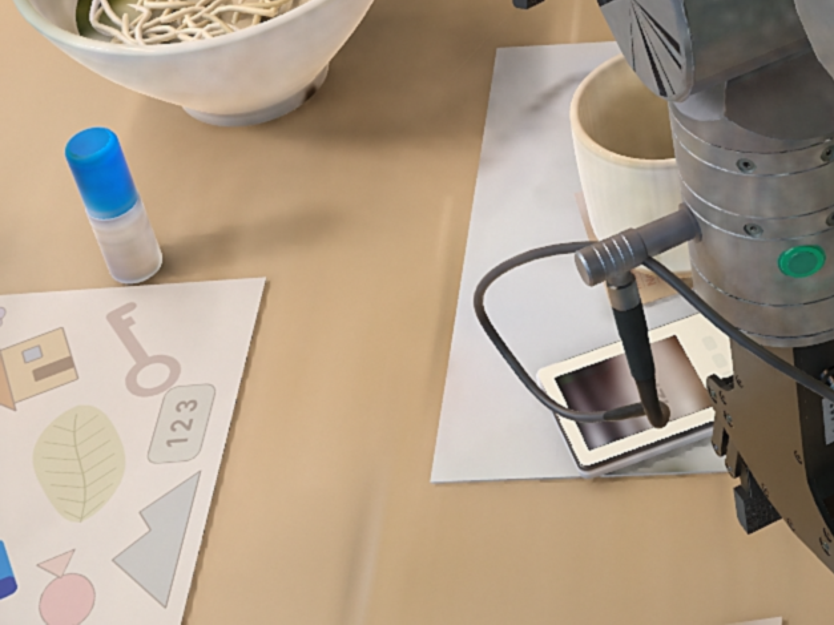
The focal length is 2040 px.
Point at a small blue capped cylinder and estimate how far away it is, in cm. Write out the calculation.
Pixel: (132, 254)
Edges: (101, 249), (152, 230)
Size in the image = sqrt((152 - 101)^2 + (249 - 230)^2) = 54 px
True size: about 2.6 cm
Depth = focal length * true size / size in the image = 2040 * 2.6 / 54 = 98.2 cm
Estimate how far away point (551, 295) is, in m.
0.931
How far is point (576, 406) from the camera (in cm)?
86.5
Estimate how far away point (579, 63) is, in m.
1.060
